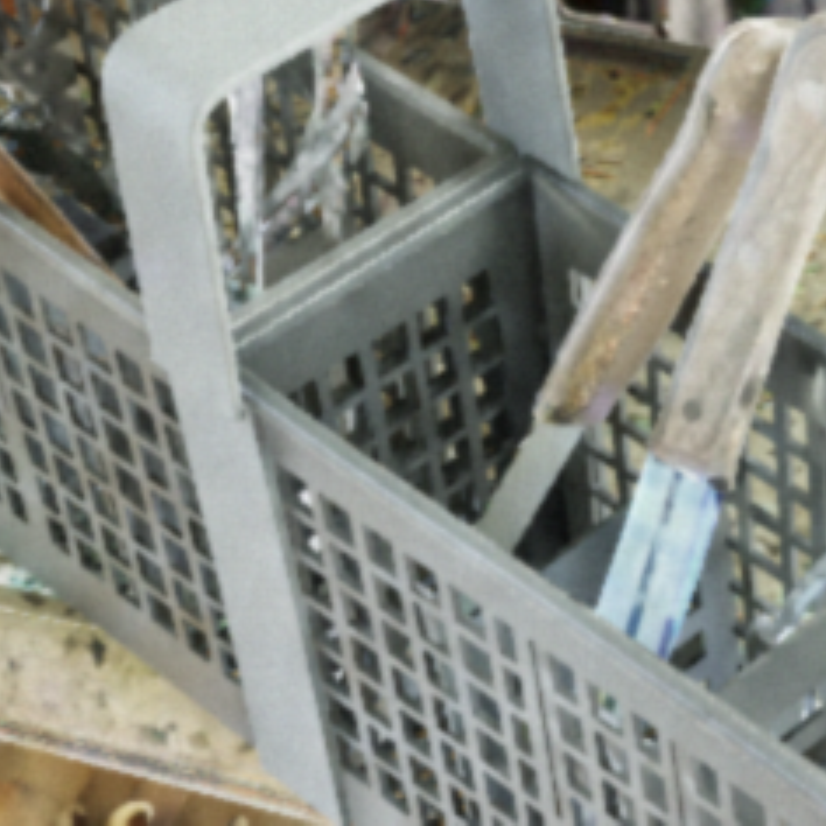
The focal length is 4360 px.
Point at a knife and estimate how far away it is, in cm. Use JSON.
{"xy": [645, 607], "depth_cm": 96.4}
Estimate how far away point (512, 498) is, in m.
0.991
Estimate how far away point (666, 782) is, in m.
0.898
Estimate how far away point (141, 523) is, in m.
1.058
